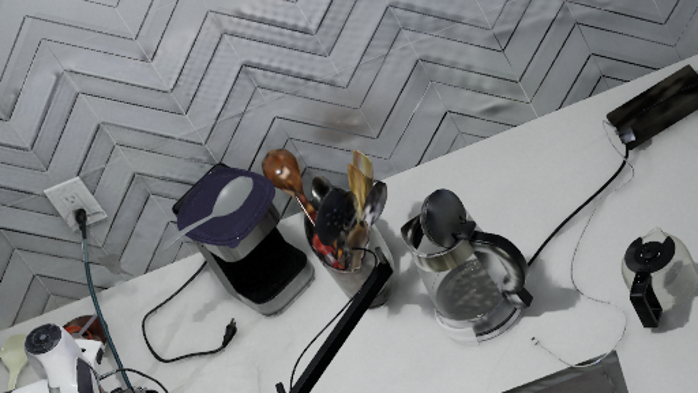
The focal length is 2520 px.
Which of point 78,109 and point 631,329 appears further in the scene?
point 78,109

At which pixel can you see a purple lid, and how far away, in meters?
(191, 213), 4.718 meters

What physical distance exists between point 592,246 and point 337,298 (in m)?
0.512

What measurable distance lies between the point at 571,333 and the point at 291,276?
0.608m

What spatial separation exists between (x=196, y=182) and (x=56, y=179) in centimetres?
28.7

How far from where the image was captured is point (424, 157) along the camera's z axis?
4.935 m

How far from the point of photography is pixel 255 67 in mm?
4728

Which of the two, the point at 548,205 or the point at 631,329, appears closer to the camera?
the point at 631,329

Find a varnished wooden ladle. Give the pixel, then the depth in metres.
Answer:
(276, 158), 4.771 metres

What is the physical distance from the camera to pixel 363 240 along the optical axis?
4.485m

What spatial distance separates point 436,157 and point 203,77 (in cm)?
51.4

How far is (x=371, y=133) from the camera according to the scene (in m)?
4.875

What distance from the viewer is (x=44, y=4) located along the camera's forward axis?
4568 mm

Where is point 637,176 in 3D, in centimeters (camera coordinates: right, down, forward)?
(53.6, -3.7, 468.5)

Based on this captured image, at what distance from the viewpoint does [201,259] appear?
16.479ft

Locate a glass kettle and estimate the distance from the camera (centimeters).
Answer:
[457, 255], 443.2 centimeters

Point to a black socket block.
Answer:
[674,98]

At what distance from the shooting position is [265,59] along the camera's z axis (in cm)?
471.7

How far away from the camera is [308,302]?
15.814 feet

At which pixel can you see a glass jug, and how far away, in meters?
[655,292], 4.398 meters

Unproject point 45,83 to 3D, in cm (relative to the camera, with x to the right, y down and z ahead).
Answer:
(-56.6, -21.0, 469.6)

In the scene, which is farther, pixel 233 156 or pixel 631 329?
pixel 233 156
